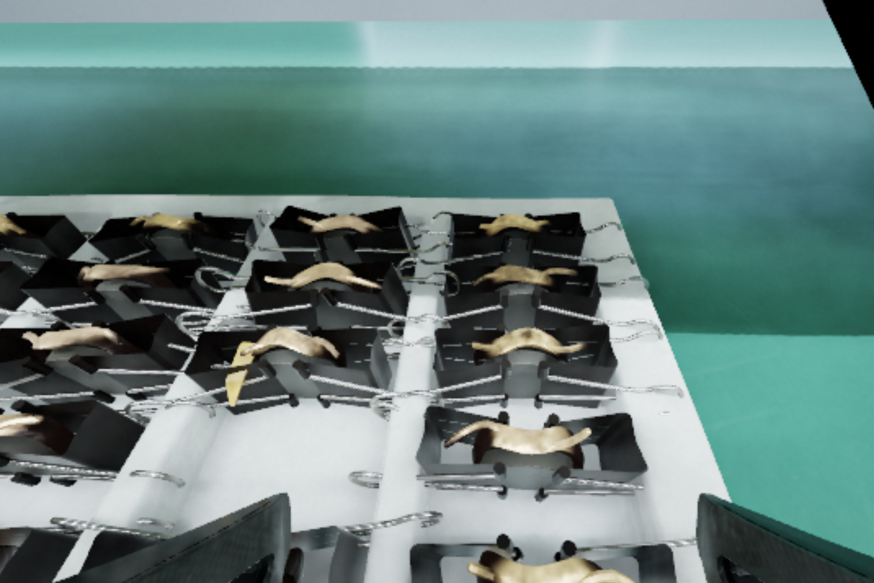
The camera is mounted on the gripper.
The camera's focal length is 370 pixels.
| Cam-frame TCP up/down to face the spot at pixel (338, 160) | up |
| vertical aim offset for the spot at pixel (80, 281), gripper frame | up: 4.4cm |
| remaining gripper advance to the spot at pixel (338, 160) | 29.3cm |
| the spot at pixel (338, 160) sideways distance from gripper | left: 13.8cm |
